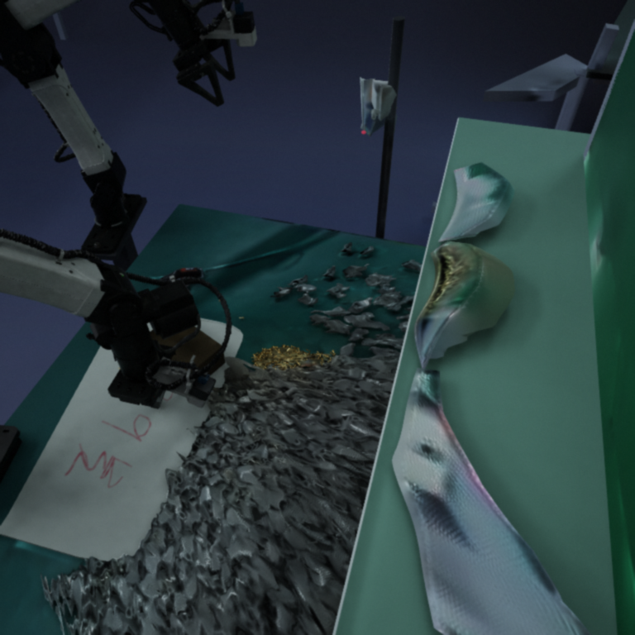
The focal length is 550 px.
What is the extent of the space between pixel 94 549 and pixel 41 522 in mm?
94

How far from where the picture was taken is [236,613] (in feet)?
2.243

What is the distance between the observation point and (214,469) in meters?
0.818

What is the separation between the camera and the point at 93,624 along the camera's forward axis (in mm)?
686

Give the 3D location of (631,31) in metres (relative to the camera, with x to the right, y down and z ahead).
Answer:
(0.424, -0.386, 0.749)

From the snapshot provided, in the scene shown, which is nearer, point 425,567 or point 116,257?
point 425,567

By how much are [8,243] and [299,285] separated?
579mm

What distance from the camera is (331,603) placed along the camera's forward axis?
0.679 metres

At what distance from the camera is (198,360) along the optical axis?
92.7 centimetres

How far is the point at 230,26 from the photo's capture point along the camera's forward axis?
92.7cm

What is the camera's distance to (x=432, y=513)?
1.546 ft

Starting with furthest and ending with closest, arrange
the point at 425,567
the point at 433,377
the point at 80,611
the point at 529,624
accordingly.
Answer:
the point at 80,611 > the point at 433,377 > the point at 425,567 > the point at 529,624

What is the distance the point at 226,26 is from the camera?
92.8cm

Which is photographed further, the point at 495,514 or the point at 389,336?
the point at 389,336

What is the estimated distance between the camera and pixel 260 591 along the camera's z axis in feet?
2.288

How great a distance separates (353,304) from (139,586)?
1.961 feet

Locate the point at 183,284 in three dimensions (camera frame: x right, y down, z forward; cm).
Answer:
(-19.1, -4.7, 79.2)

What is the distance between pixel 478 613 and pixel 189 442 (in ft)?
1.836

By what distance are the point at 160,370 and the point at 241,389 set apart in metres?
0.157

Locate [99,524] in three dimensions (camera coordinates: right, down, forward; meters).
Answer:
(-0.307, 0.292, 0.781)

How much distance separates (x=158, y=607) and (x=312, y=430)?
1.035ft

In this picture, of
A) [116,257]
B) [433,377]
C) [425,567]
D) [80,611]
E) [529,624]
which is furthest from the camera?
[116,257]

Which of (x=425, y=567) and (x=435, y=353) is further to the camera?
(x=435, y=353)
